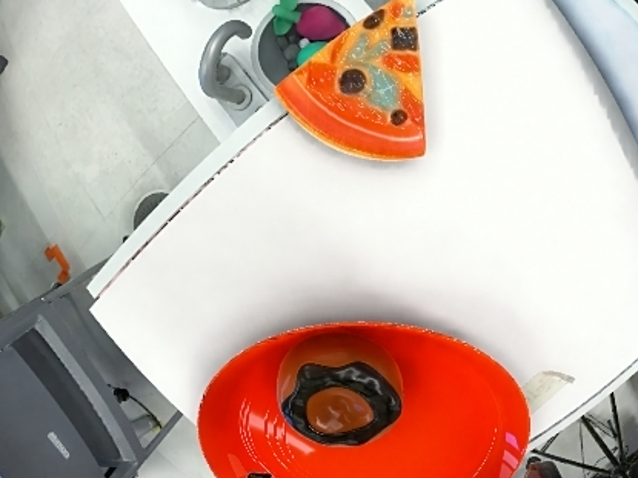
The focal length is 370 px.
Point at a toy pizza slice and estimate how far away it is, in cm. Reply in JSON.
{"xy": [366, 60], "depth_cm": 13.1}
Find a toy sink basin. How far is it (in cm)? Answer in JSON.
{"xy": [271, 69], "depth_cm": 52.5}
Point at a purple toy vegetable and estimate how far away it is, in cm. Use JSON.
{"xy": [322, 22], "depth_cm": 47.4}
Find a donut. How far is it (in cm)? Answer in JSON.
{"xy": [357, 395], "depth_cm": 14.7}
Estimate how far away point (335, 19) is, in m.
0.484
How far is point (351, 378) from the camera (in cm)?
14.3
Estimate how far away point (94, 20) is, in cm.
87.3
